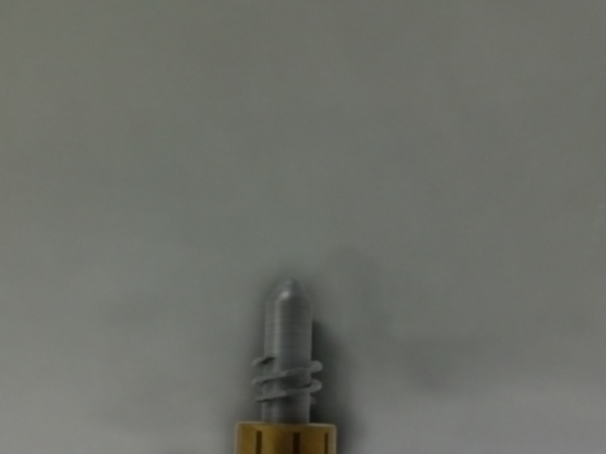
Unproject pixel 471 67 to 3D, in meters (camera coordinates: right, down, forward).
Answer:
(0.042, -0.040, 0.237)

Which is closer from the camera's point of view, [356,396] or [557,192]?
[356,396]

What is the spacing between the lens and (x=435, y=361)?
0.726 feet

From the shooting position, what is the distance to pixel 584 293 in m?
0.234

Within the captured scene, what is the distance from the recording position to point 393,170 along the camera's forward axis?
0.744ft

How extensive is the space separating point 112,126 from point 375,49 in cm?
6.7

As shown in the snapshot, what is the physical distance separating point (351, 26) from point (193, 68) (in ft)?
0.135

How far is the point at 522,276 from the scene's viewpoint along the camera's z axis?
23.1cm

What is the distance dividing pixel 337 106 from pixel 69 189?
66 mm

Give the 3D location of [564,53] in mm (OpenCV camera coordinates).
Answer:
(67, -45, 244)

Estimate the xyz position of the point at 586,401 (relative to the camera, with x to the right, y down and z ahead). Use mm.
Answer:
(69, 42, 229)

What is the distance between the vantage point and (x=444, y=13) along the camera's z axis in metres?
0.237

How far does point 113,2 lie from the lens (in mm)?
216

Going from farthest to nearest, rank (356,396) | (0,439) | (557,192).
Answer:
1. (557,192)
2. (356,396)
3. (0,439)

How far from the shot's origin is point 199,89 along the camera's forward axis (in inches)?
8.59

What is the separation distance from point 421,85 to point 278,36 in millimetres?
37

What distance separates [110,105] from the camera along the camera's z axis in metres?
0.212

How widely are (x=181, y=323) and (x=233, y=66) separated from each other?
0.201 ft

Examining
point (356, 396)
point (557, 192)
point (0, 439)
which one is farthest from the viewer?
point (557, 192)

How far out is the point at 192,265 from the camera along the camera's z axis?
211mm

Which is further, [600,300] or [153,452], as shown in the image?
[600,300]

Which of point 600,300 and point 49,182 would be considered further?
point 600,300
